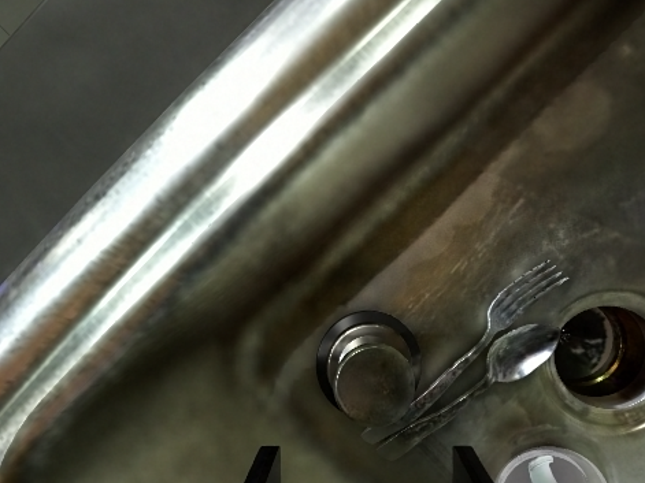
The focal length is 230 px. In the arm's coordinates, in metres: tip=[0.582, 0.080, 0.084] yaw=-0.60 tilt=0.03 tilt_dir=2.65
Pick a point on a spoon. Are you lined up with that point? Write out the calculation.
Spoon: pixel (522, 357)
Spot straight below the gripper: (362, 389)
Offset right in the image ~ 0.127 m
Offset up in the image ~ 0.002 m
Image right, in the arm's axes = (cos(yaw), sin(yaw)) = (cos(-0.60), sin(-0.60)) = (0.825, -0.565)
Image up, in the arm's axes = (-sin(yaw), cos(yaw)) = (0.565, 0.825)
Move = offset right * image right + offset up * image up = 0.127 * (0.825, -0.565) + 0.002 * (0.565, 0.825) = (0.106, -0.070) m
New position = tip + move = (0.582, 0.080) + (0.106, -0.070) = (0.688, 0.010) m
Distance to move = sqrt(0.106**2 + (-0.070)**2) = 0.127 m
Lined up (within 0.02 m)? 0.127 >= 0.02, so no
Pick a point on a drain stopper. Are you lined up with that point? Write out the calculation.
Drain stopper: pixel (380, 360)
Spot straight below the gripper: (362, 389)
Offset right in the image ~ 0.011 m
Offset up in the image ~ 0.017 m
Image right, in the arm's axes = (cos(yaw), sin(yaw)) = (cos(-0.60), sin(-0.60)) = (0.825, -0.565)
Image up, in the arm's axes = (-sin(yaw), cos(yaw)) = (0.565, 0.825)
Move = offset right * image right + offset up * image up = 0.011 * (0.825, -0.565) + 0.017 * (0.565, 0.825) = (0.019, 0.008) m
New position = tip + move = (0.582, 0.080) + (0.019, 0.008) = (0.601, 0.088) m
Distance to move = sqrt(0.019**2 + 0.008**2) = 0.021 m
Lined up (within 0.02 m)? 0.021 >= 0.02, so no
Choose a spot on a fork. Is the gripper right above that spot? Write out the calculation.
Fork: pixel (499, 320)
Spot straight below the gripper: (362, 389)
Offset right in the image ~ 0.107 m
Offset up in the image ~ 0.032 m
Image right, in the arm's axes = (cos(yaw), sin(yaw)) = (cos(-0.60), sin(-0.60)) = (0.825, -0.565)
Image up, in the arm's axes = (-sin(yaw), cos(yaw)) = (0.565, 0.825)
Move = offset right * image right + offset up * image up = 0.107 * (0.825, -0.565) + 0.032 * (0.565, 0.825) = (0.106, -0.034) m
New position = tip + move = (0.582, 0.080) + (0.106, -0.034) = (0.688, 0.046) m
Distance to move = sqrt(0.106**2 + (-0.034)**2) = 0.111 m
Lined up (within 0.02 m)? 0.111 >= 0.02, so no
